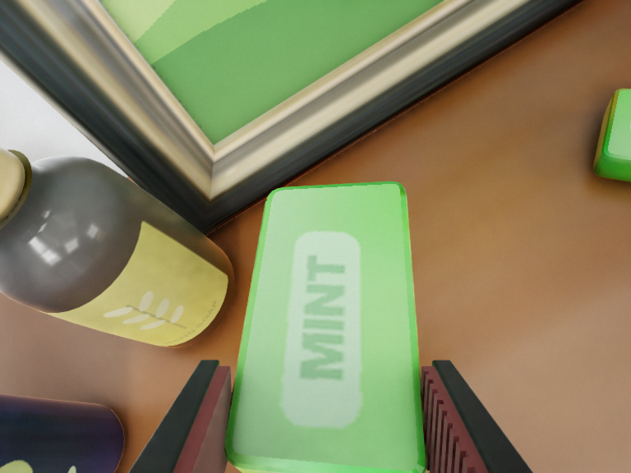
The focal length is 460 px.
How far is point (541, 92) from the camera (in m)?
0.30
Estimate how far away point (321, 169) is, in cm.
32.3
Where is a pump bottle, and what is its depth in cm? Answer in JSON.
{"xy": [98, 272], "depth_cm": 19.7}
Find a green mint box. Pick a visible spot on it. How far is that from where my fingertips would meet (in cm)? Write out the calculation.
Where the fingertips would meet: at (325, 402), depth ~ 11.7 cm
Green mint box: at (353, 356), depth ~ 11.7 cm
Forward = object depth - fingertip depth = 11.7 - 11.7 = 0.0 cm
Right of the fingertips ~ 0.7 cm
Down from the fingertips ~ -1.1 cm
Distance = sqrt(forward**2 + right**2 + down**2) = sqrt(0.0**2 + 0.7**2 + (-1.1)**2) = 1.3 cm
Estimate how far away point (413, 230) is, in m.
0.29
